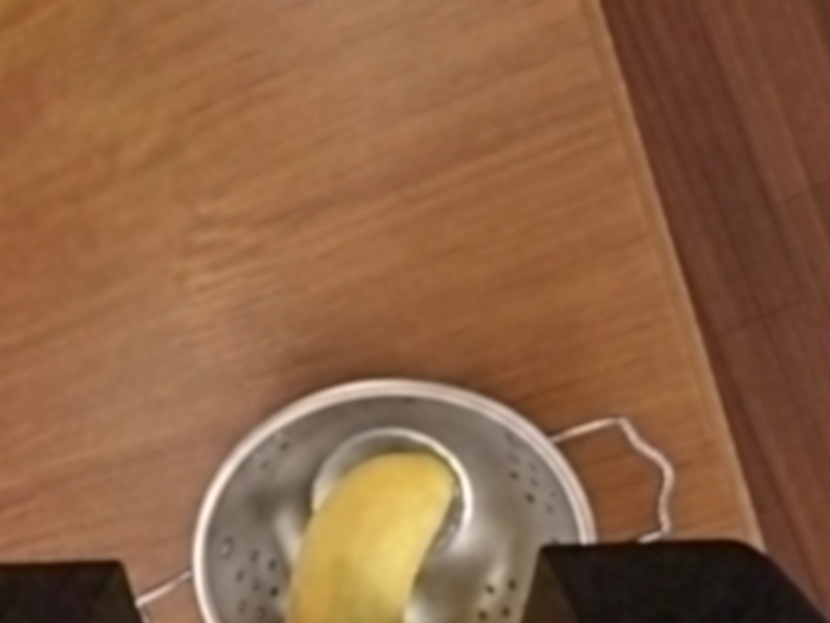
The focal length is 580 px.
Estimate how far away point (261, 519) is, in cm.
15.8
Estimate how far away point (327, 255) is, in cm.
16.4
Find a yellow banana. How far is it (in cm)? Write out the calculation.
Location: (366, 562)
Endpoints: (300, 545), (412, 577)
Span in the image = √((412 - 300)² + (577 - 545)²) = 116 px
Actual span ≈ 2.8 cm
Depth = focal length · actual span / span in the image = 580 · 2.8 / 116 = 14.0 cm
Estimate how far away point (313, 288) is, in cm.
16.6
